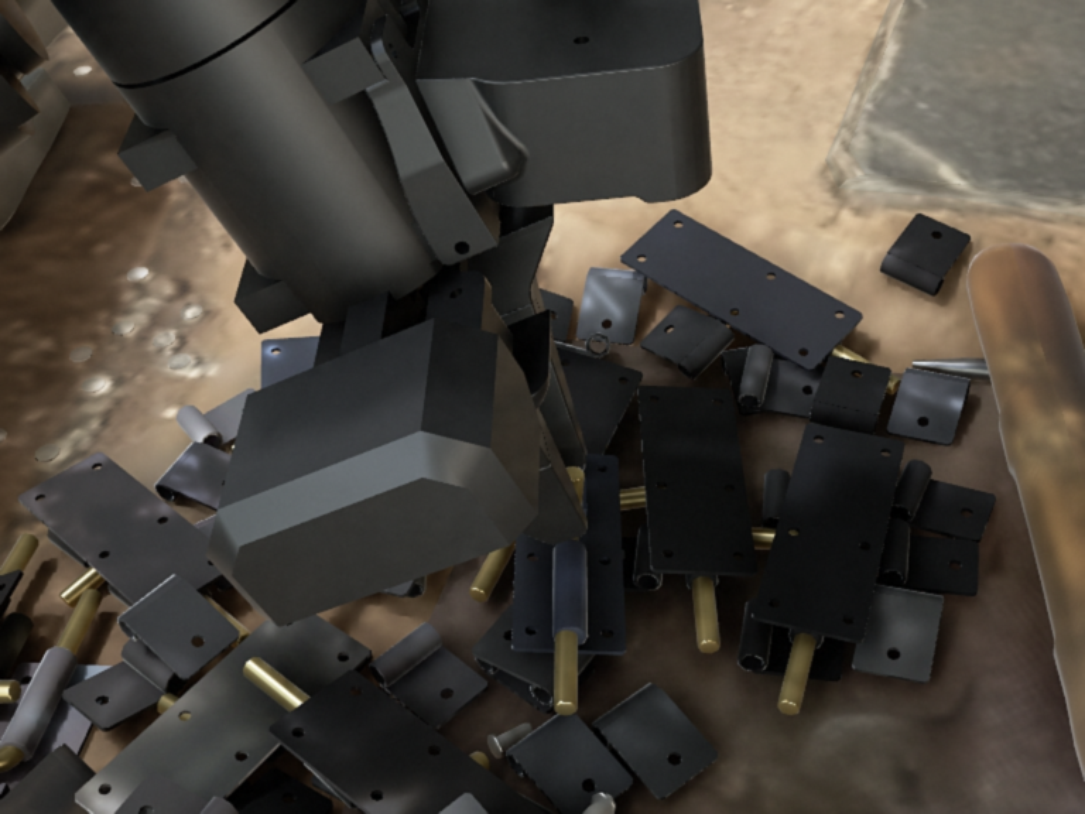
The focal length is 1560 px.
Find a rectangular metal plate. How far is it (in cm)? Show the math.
Location: (841, 505)
Opposite edges: (767, 561), (875, 584)
Span in pixels = √((875 − 767)² + (584 − 561)²) = 110 px
Actual span ≈ 2.8 cm
Depth = focal length × actual span / span in pixels = 1560 × 2.8 / 110 = 39.7 cm
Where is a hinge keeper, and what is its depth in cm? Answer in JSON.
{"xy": [944, 516], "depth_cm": 42.6}
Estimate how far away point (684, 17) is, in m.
0.31
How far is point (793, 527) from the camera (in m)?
0.41
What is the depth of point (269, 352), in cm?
48.3
